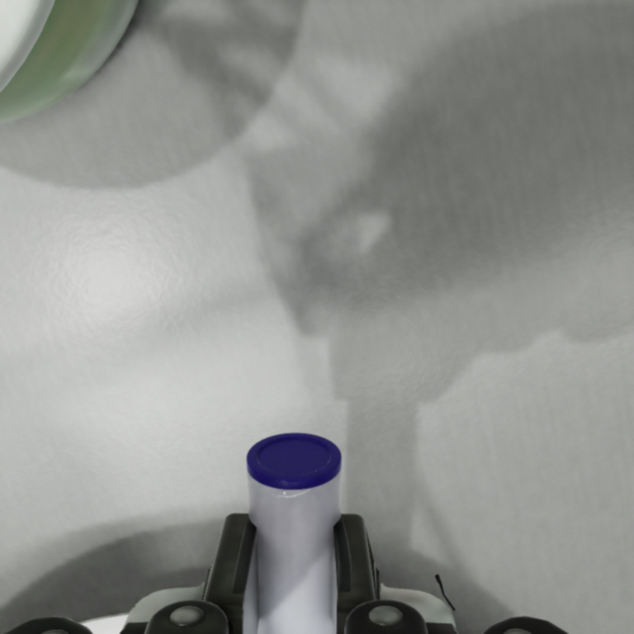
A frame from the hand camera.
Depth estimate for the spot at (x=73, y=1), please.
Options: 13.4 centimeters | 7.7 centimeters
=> 13.4 centimeters
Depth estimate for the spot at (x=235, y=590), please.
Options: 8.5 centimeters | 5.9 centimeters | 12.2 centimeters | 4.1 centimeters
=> 12.2 centimeters
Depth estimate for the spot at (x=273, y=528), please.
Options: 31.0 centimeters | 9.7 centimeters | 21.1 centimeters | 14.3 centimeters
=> 14.3 centimeters
